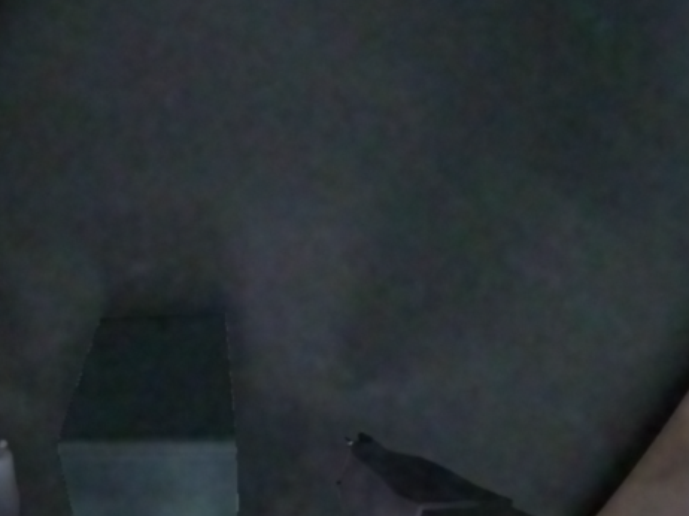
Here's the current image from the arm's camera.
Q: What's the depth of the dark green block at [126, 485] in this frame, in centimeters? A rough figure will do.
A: 6cm
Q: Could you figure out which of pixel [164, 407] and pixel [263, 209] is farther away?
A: pixel [263, 209]
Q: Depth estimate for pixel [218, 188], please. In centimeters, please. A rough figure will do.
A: 9cm
